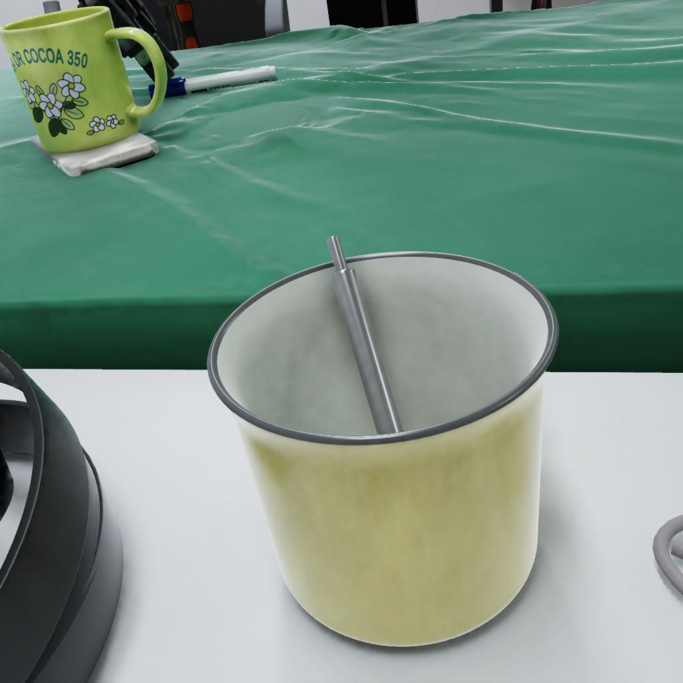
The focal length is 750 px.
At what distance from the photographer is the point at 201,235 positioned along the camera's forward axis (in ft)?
1.440

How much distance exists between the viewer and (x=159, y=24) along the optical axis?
223.1 centimetres

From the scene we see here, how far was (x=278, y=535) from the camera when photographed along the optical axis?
0.705 ft

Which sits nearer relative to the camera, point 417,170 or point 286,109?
point 417,170

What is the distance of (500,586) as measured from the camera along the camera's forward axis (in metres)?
0.213

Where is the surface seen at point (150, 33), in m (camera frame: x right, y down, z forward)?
(-0.196, -0.315, 0.765)

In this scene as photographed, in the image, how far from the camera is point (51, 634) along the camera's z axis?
20.0 centimetres

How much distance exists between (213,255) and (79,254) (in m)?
0.091

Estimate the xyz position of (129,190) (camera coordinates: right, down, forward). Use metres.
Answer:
(-0.149, -0.106, 0.525)

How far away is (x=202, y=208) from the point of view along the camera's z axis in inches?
19.06

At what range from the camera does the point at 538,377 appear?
0.590 ft

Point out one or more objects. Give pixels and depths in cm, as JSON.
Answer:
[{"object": "yellow green mug", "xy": [87, 107], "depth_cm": 58.6}, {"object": "small rod", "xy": [389, 414], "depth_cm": 22.7}, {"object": "black band", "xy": [54, 507], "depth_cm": 20.7}, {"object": "black coiled strap", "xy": [90, 643], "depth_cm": 22.7}, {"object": "white stick", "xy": [221, 79], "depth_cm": 76.1}]

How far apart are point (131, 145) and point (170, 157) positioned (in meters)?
0.034

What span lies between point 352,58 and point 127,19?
0.242 meters

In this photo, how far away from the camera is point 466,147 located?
0.512m

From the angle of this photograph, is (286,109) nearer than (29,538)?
No

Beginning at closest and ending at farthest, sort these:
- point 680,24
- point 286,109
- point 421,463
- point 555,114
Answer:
point 421,463 → point 555,114 → point 286,109 → point 680,24

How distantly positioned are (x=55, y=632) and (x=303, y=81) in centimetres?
60.7
